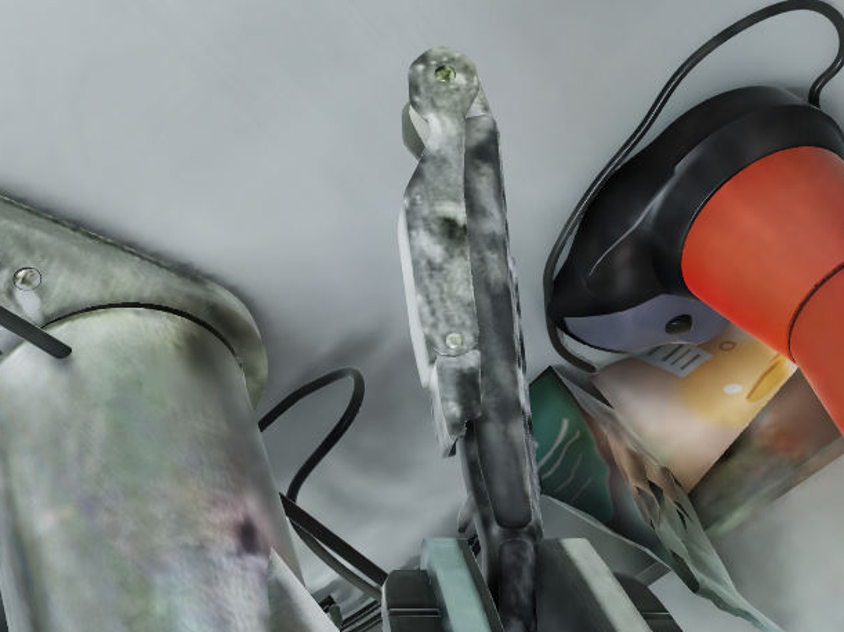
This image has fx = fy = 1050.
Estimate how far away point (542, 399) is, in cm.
65.9
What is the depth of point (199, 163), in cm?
51.0
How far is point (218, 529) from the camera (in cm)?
42.1
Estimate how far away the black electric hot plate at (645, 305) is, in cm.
57.9
